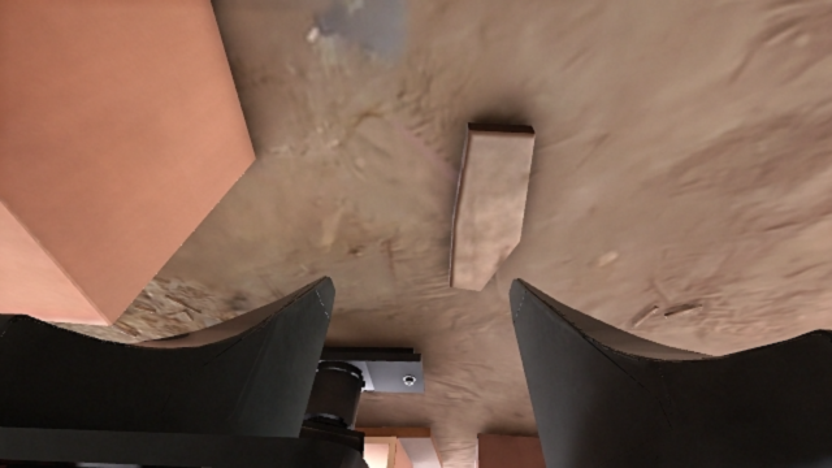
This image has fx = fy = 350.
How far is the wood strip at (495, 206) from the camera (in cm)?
26.9
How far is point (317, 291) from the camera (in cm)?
13.2
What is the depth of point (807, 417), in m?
0.036
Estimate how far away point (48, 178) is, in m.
0.123
